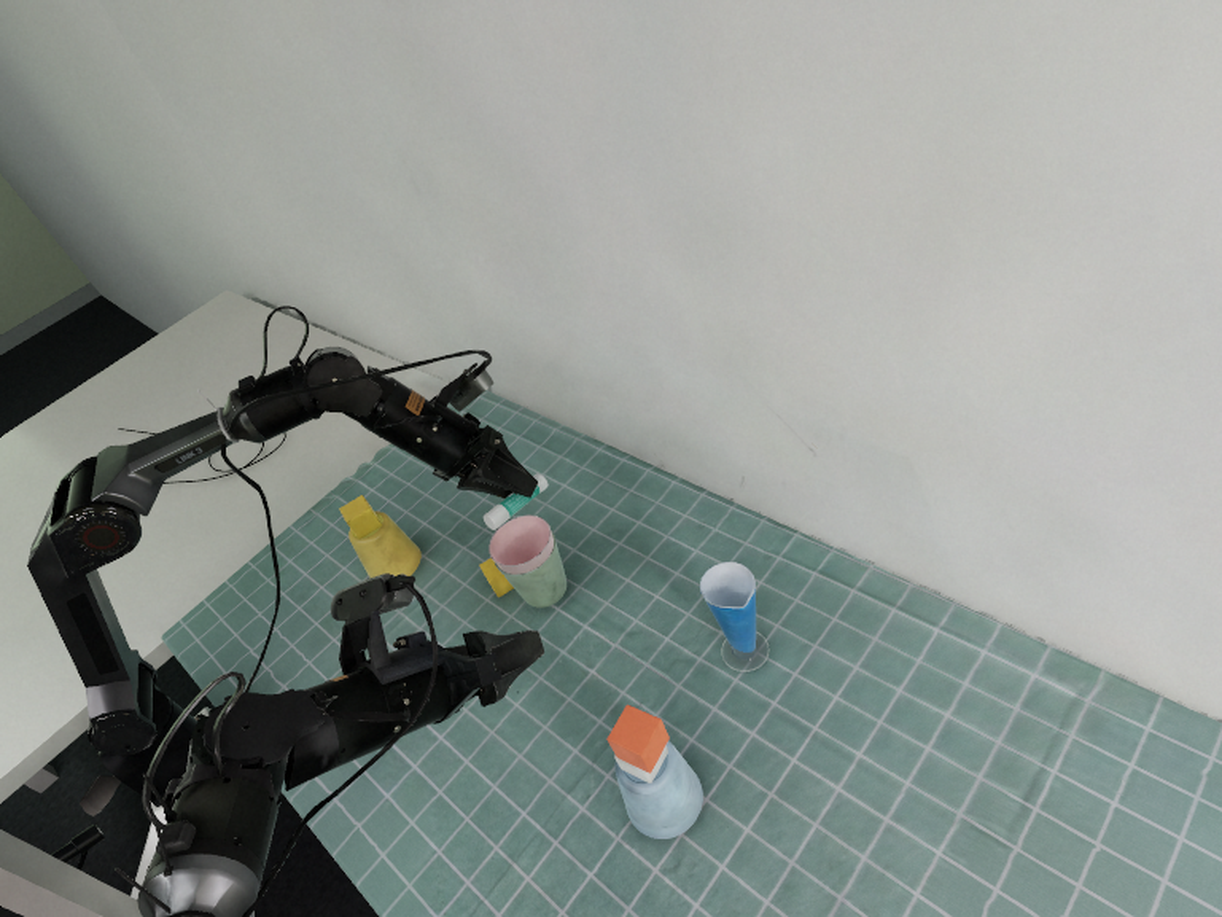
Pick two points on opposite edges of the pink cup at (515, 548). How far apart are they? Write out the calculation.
Real size ≈ 7.8 cm
Edges: (496, 563), (548, 524)
Size in the image = √((548 − 496)² + (563 − 524)²) = 65 px
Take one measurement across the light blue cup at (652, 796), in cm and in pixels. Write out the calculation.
Real size ≈ 7.4 cm
Edges: (625, 807), (698, 778)
Size in the image = √((698 − 625)² + (807 − 778)²) = 79 px
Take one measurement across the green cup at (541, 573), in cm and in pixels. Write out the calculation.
Real size ≈ 6.1 cm
Edges: (515, 588), (561, 564)
Size in the image = √((561 − 515)² + (588 − 564)²) = 52 px
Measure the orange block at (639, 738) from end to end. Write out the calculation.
Real size ≈ 4.8 cm
Edges: (614, 725), (663, 750)
Size in the image = √((663 − 614)² + (750 − 725)²) = 55 px
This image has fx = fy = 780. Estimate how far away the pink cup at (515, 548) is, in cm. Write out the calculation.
Distance = focal length × real size / size in the image = 780 × 7.8 / 65 = 93.6 cm
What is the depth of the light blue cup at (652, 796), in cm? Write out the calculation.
Distance = focal length × real size / size in the image = 780 × 7.4 / 79 = 73.1 cm
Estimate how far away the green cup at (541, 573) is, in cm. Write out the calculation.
Distance = focal length × real size / size in the image = 780 × 6.1 / 52 = 91.5 cm
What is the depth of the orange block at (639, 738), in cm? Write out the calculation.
Distance = focal length × real size / size in the image = 780 × 4.8 / 55 = 68.1 cm
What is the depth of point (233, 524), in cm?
130.1
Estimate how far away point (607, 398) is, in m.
1.064
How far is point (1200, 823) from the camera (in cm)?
62.6
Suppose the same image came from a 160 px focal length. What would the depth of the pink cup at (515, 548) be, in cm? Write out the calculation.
Distance = focal length × real size / size in the image = 160 × 7.8 / 65 = 19.2 cm
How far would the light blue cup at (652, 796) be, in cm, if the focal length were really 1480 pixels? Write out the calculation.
Distance = focal length × real size / size in the image = 1480 × 7.4 / 79 = 138.6 cm
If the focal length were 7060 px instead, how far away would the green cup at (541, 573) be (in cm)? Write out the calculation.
Distance = focal length × real size / size in the image = 7060 × 6.1 / 52 = 828.2 cm
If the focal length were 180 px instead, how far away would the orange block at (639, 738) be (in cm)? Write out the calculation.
Distance = focal length × real size / size in the image = 180 × 4.8 / 55 = 15.7 cm
